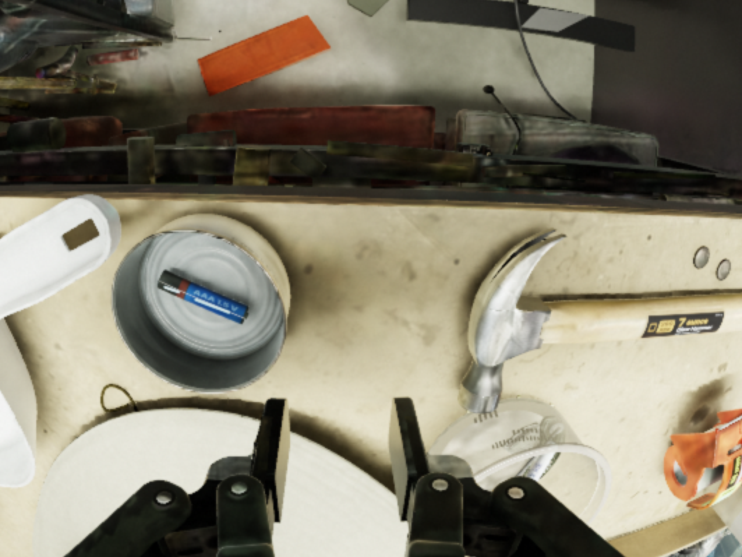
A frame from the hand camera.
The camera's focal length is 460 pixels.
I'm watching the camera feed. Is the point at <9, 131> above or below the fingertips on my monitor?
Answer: Above.
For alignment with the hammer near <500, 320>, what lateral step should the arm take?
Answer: Right by 82 mm.
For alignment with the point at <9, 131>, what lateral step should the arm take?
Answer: Left by 299 mm.
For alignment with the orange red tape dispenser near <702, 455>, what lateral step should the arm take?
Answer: Right by 266 mm.
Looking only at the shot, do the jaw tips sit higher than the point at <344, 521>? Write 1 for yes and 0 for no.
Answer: 1.
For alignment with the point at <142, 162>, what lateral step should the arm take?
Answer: Left by 161 mm.
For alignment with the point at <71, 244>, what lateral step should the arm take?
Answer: Left by 147 mm.
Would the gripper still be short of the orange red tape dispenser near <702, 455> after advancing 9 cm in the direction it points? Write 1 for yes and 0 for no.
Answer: 0
